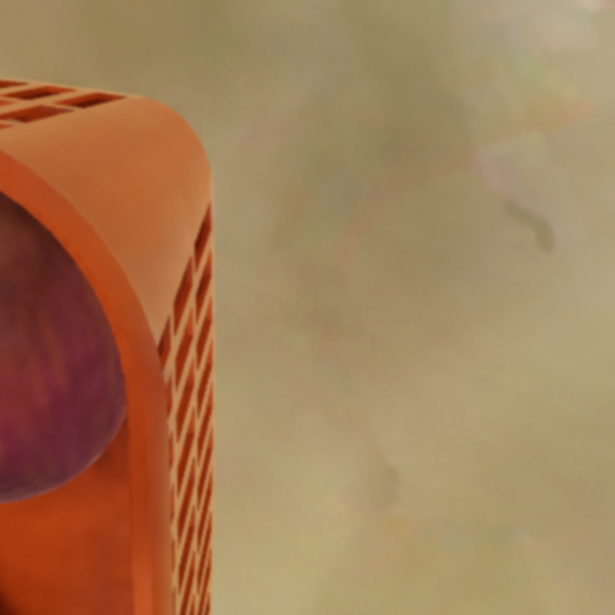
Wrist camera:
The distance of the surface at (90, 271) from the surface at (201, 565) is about 126 mm.
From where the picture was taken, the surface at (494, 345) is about 728 mm away.
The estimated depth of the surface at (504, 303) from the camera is 719 mm.
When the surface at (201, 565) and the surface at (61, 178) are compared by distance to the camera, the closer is the surface at (61, 178).
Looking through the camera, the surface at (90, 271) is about 192 mm away.
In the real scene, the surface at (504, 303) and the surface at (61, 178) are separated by 525 mm, point to point.
